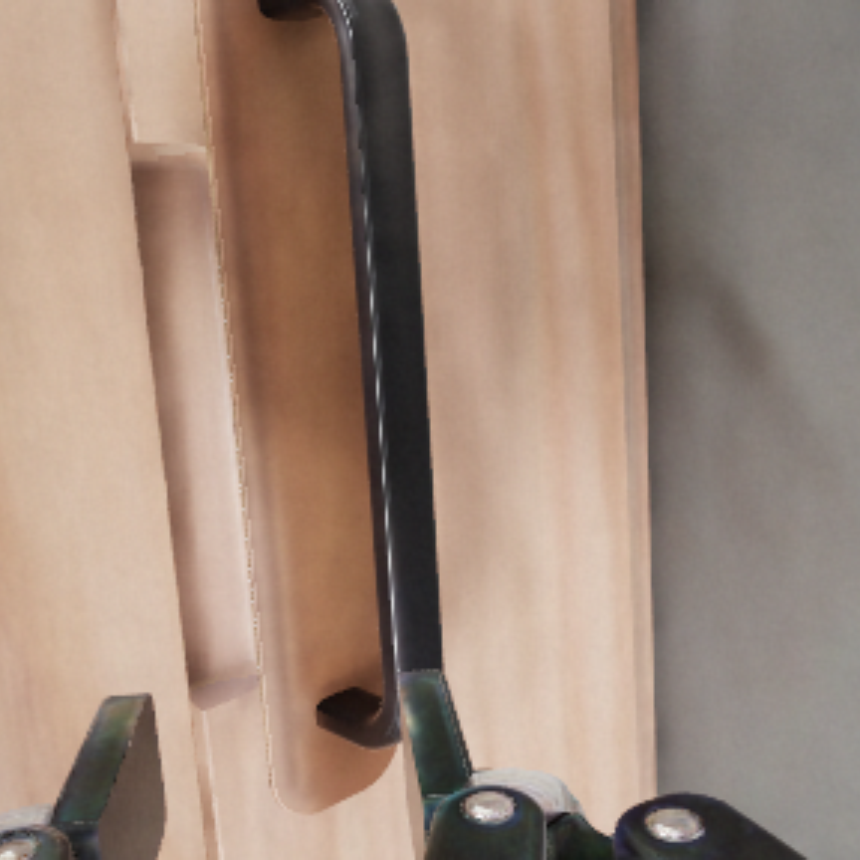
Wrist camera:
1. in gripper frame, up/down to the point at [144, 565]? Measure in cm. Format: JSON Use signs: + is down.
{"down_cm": -0.7}
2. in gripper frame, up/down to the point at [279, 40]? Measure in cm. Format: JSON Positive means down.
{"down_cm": -11.6}
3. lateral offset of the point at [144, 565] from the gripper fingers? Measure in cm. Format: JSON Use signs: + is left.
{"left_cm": 3.2}
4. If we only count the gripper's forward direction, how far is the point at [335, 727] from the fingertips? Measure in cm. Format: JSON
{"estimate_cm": 7.9}
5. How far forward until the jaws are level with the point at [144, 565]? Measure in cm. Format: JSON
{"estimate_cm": 6.8}
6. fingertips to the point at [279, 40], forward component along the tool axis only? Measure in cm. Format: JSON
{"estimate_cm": 9.3}
